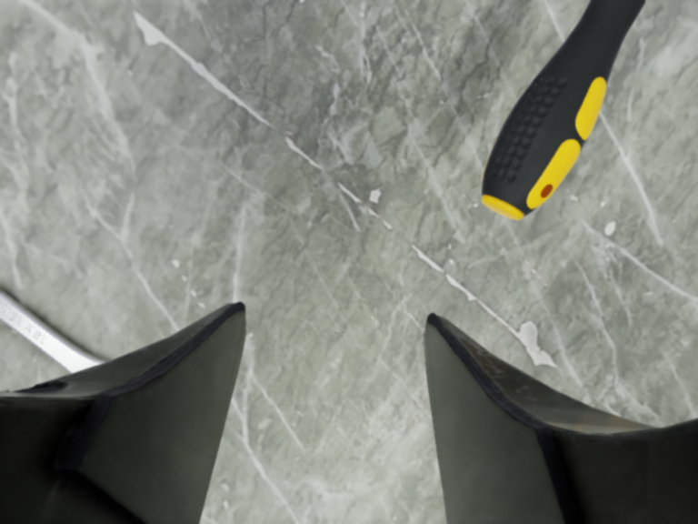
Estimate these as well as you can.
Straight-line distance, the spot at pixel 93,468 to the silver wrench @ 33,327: 27.0 cm.
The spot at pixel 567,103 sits 17.7 cm from the camera.
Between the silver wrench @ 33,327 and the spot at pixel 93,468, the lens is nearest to the spot at pixel 93,468.
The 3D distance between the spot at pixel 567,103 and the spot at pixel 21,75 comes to 30.1 cm.
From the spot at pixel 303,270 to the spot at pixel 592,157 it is 18.5 cm.
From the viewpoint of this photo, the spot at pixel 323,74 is 27.7 cm away.
